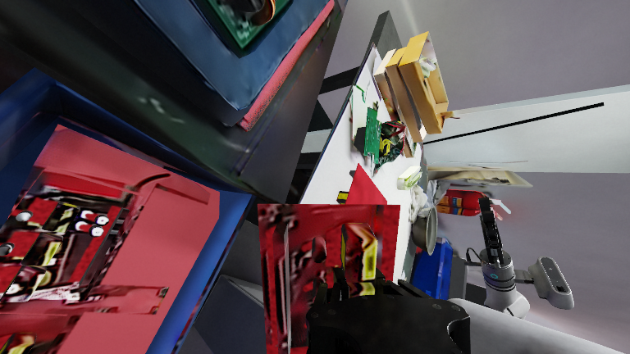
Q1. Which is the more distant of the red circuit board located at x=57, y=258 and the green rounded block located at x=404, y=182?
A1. The green rounded block, it's more distant.

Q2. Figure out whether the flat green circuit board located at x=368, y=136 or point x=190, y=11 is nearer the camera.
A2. Looks like point x=190, y=11.

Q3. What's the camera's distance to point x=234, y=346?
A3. Depth: 51.2 cm.

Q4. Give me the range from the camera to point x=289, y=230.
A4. Around 18.3 cm.

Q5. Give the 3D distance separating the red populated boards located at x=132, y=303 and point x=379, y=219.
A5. 49.2 cm or so.

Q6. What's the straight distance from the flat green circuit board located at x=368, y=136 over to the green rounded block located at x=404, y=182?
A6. Approximately 29.2 cm.

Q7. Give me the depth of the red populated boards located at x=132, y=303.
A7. About 38.5 cm from the camera.

